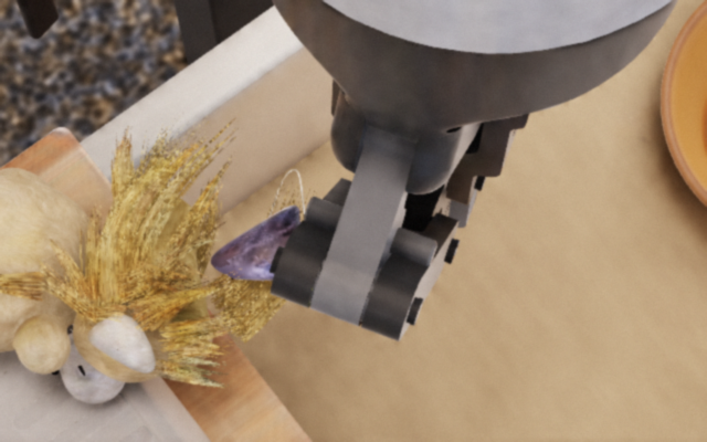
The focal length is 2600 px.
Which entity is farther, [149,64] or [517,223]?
[149,64]

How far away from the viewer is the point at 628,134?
0.723 meters

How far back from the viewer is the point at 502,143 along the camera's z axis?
474 millimetres

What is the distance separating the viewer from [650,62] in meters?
0.729

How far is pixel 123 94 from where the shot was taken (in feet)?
3.928

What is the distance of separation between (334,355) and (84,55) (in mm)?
526

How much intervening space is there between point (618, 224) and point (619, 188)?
0.011 meters

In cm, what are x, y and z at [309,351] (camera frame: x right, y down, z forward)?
(-1.2, 3.5, 70.4)

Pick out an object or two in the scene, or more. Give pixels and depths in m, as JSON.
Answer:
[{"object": "stuffed toy", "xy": [105, 296], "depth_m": 0.561}]

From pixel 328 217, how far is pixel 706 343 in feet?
0.872

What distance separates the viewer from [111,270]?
565mm

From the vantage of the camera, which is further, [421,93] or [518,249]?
[518,249]

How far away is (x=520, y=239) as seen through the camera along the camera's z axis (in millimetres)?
715

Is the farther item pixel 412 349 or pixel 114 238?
pixel 412 349

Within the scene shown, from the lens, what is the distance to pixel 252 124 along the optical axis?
670 millimetres

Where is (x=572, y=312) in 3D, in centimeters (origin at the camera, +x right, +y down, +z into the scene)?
(6.0, 2.5, 70.8)

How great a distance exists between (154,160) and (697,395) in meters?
0.187

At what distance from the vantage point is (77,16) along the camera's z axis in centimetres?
120.9
